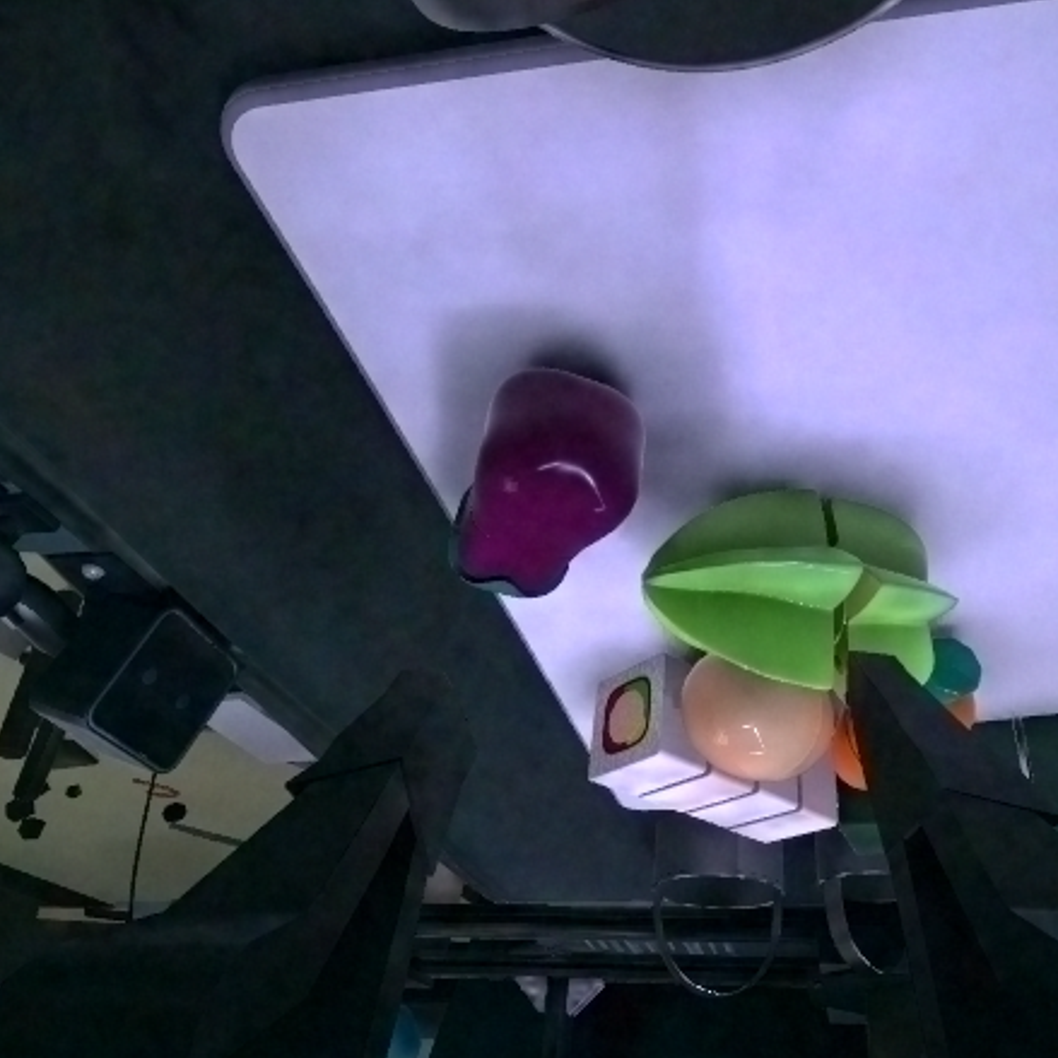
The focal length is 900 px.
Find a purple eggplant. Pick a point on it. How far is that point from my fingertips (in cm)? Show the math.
Where the fingertips would meet: at (661, 678), depth ≈ 15.6 cm
Purple eggplant: at (562, 492), depth ≈ 18.4 cm
Ahead = object depth − fingertip depth = 18.4 − 15.6 = 2.8 cm
Right of the fingertips ≈ -2.0 cm
Down from the fingertips ≈ -3.3 cm
Straight-line distance = √(ahead² + right² + down²) = √(2.8² + (-2.0)² + (-3.3)²) = 4.8 cm
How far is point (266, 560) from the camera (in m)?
0.286
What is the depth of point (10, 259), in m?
0.192
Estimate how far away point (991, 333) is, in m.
0.186
